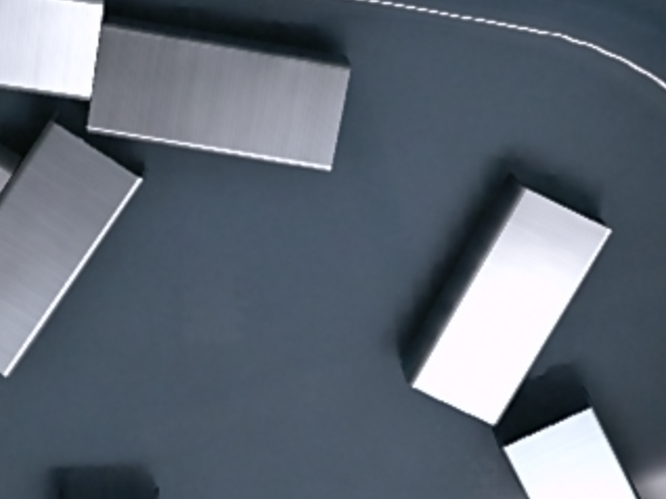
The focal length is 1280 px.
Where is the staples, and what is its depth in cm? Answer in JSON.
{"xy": [480, 315], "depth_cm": 15.3}
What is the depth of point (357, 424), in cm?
16.4
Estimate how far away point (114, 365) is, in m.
0.16
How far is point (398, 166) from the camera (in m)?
0.15
